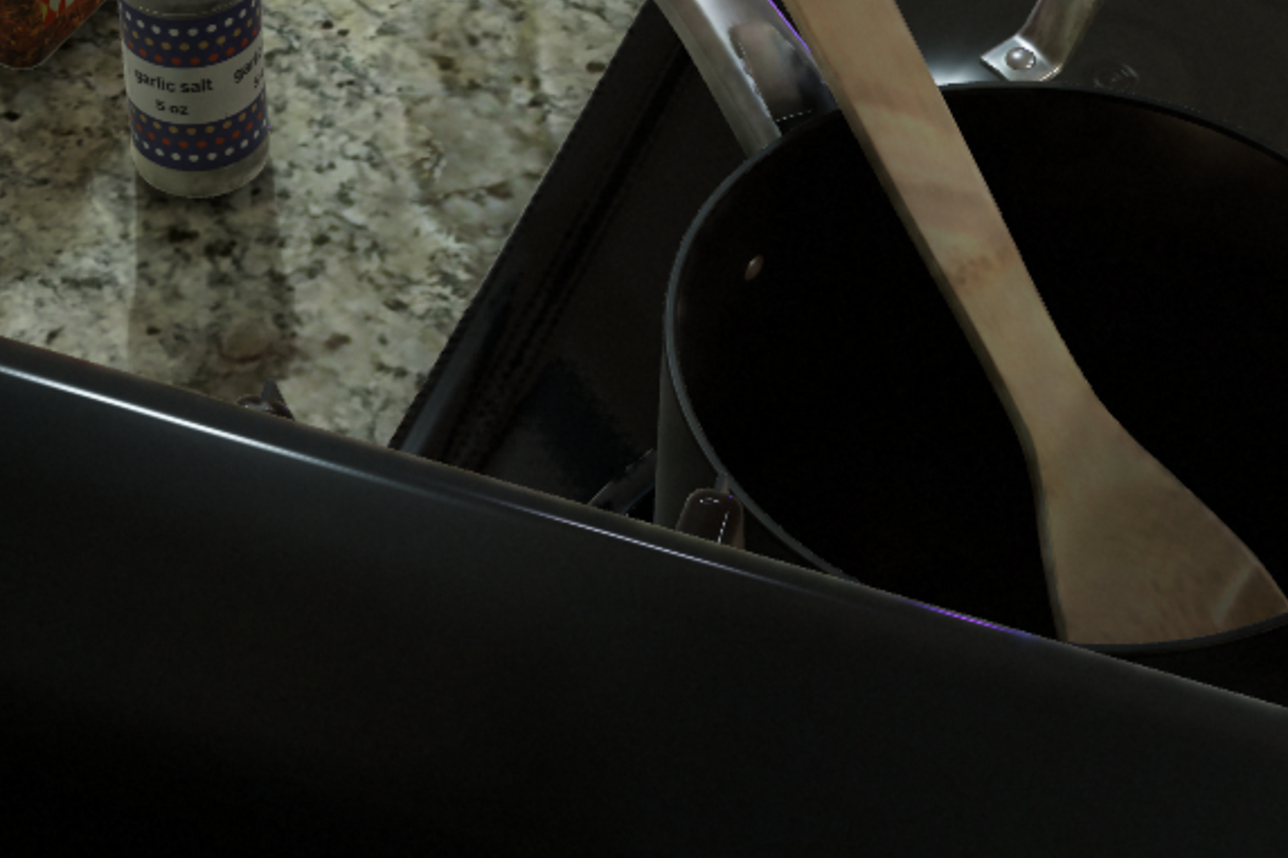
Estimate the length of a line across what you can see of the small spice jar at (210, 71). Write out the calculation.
Real size ≈ 4.2 cm
Endpoints: (126, 80), (265, 66)
Size in pixels = √((265 - 126)² + (80 - 66)²) = 140 px
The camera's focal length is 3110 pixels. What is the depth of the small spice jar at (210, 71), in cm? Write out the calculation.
Depth = focal length × real size / size in pixels = 3110 × 4.2 / 140 = 93.3 cm
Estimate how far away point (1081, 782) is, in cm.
39.6
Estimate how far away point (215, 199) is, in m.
0.968
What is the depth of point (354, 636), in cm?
40.9
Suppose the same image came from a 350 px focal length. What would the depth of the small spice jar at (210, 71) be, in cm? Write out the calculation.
Depth = focal length × real size / size in pixels = 350 × 4.2 / 140 = 10.5 cm
